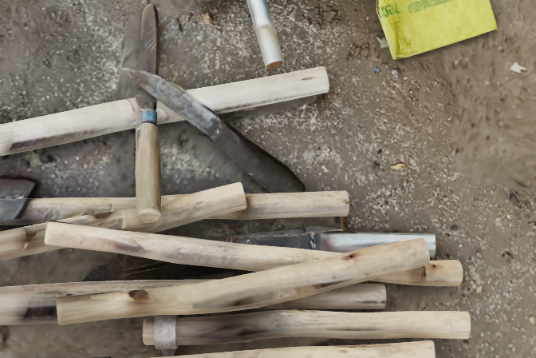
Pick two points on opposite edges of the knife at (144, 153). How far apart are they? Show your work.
Real size ~ 3.4 cm
Opposite edges: (135, 153), (160, 153)
Size in pixels = 160 - 135 = 25 px
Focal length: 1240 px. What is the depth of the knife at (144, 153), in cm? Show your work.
Depth = focal length * real size / size in pixels = 1240 * 3.4 / 25 = 168.6 cm
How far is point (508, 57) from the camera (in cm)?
186.7
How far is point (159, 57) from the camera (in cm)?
180.8
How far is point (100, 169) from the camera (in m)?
1.79
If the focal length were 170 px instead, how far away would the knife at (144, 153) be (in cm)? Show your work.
Depth = focal length * real size / size in pixels = 170 * 3.4 / 25 = 23.1 cm
